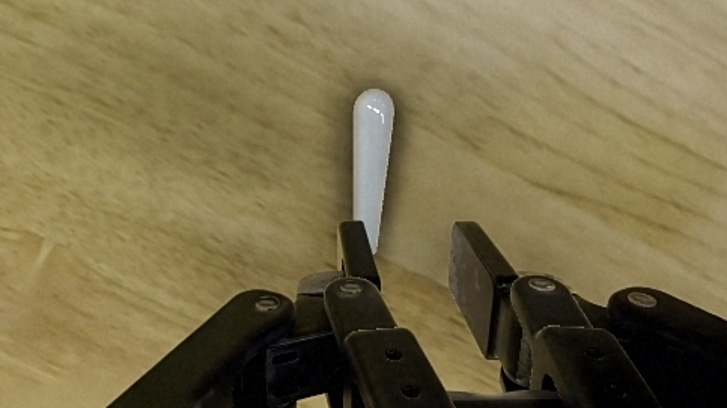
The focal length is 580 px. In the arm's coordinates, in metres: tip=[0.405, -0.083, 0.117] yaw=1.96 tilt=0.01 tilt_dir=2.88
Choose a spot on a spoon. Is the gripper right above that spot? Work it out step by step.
Spoon: pixel (366, 109)
Where the gripper would land: (382, 195)
Gap right in the picture ≈ -0.008 m
Gap up in the picture ≈ 0.035 m
Picture right, in the arm's axes = (cos(yaw), sin(yaw)) = (cos(1.96), sin(1.96)) = (-0.379, 0.925)
Picture up, in the arm's axes = (-sin(yaw), cos(yaw)) = (-0.925, -0.379)
Move = gap right * picture right + gap up * picture up = -0.008 * (-0.379, 0.925) + 0.035 * (-0.925, -0.379) = (-0.029, -0.021) m
New position = tip + move = (0.405, -0.083) + (-0.029, -0.021) = (0.376, -0.104) m
Distance to move = sqrt((-0.029)^2 + (-0.021)^2) = 0.036 m
Lined up (within 0.02 m)? 0.036 >= 0.02, so no
